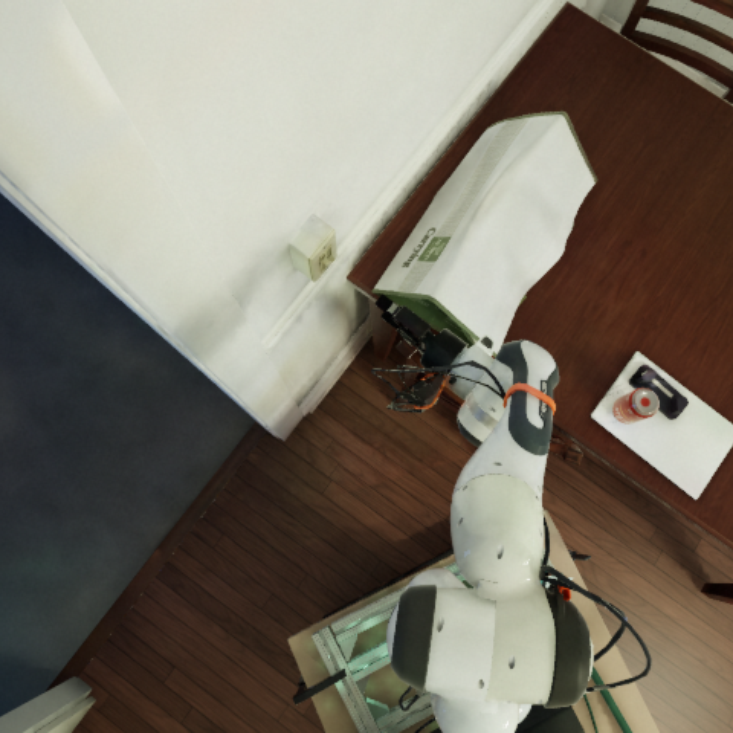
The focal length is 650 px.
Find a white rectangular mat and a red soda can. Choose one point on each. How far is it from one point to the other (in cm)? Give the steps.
White rectangular mat: at (701, 448), depth ≈ 149.1 cm
Red soda can: at (625, 405), depth ≈ 141.0 cm
Gap across the image ≈ 22.7 cm
Depth gap = 149.1 − 141.0 = 8.1 cm
Total distance = √(gap across the image² + depth gap²) = √(22.7² + 8.1²) = 24.1 cm
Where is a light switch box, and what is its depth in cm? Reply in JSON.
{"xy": [304, 243], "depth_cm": 110.8}
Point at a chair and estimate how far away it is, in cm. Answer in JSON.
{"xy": [713, 35], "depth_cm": 182.6}
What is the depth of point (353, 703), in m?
1.300
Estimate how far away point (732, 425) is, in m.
1.507
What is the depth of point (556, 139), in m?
1.456
